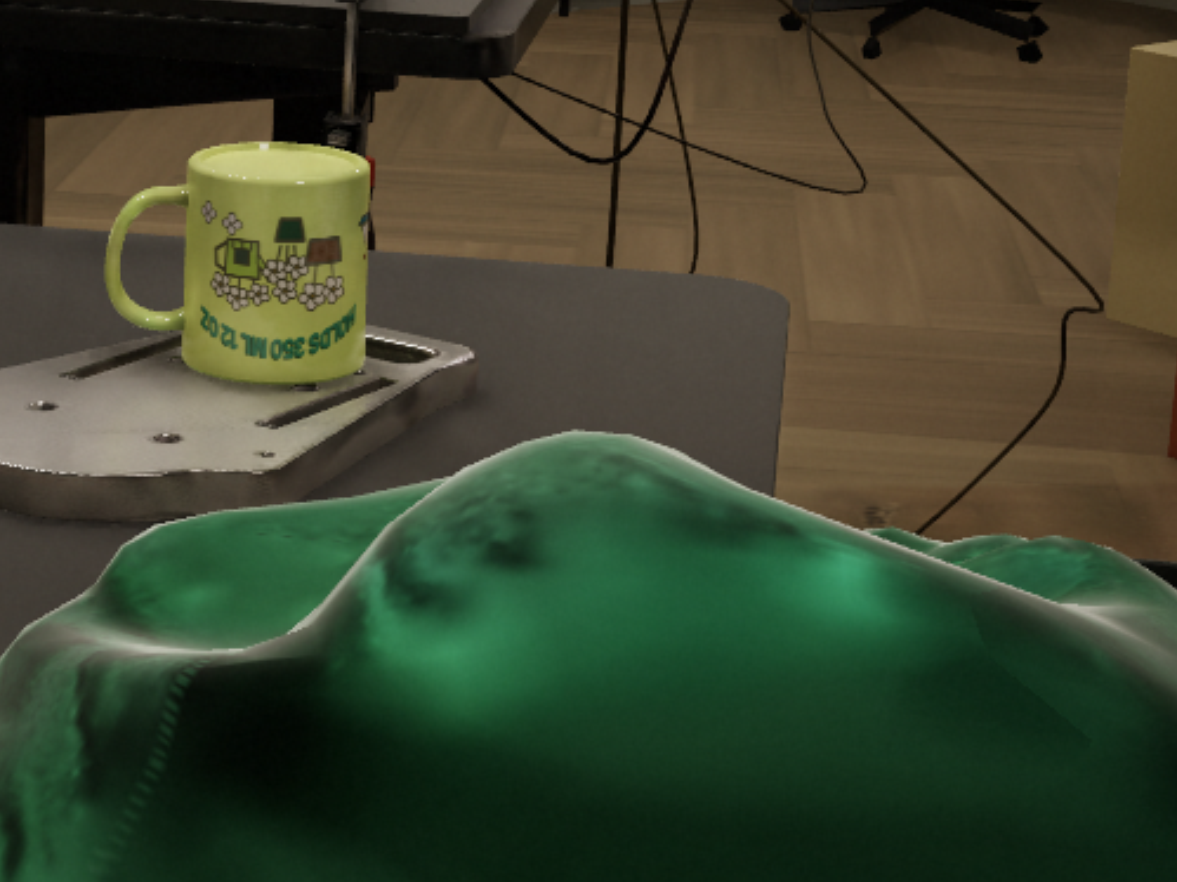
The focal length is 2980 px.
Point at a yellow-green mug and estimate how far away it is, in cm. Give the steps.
Pixel: (248, 267)
Endpoints: (106, 258), (367, 265)
Span in the image = √((367 - 106)² + (265 - 258)²) = 261 px
True span ≈ 12.1 cm
Depth = focal length × true span / span in the image = 2980 × 12.1 / 261 = 138.2 cm
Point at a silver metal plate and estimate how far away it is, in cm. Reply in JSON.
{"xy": [69, 458], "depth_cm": 124.5}
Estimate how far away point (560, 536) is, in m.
0.606
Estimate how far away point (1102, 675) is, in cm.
58.7
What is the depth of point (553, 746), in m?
0.571
